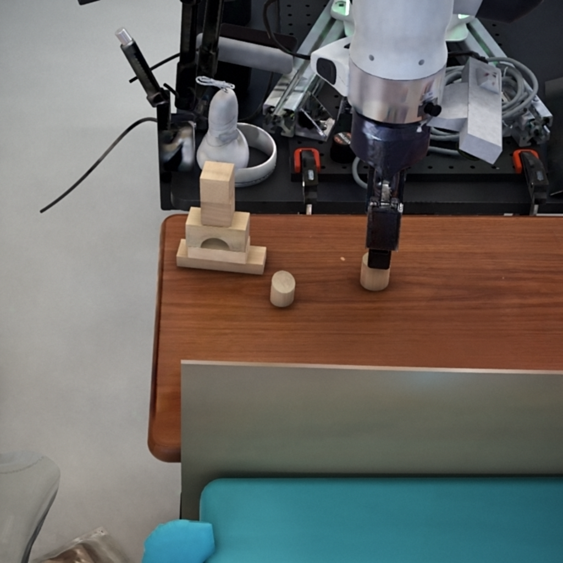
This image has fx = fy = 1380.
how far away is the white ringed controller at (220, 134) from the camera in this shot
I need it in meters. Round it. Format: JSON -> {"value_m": 1.6}
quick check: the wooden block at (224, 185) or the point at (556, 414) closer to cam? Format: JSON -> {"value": "point at (556, 414)"}
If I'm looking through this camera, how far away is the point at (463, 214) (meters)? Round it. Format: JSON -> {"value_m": 2.7}
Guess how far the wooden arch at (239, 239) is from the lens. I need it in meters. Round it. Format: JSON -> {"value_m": 1.4}
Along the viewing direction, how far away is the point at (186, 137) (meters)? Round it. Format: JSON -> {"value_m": 1.6}
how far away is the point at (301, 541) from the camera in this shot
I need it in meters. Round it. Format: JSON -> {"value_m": 1.2}
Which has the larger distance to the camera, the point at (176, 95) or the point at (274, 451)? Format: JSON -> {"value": "point at (176, 95)"}
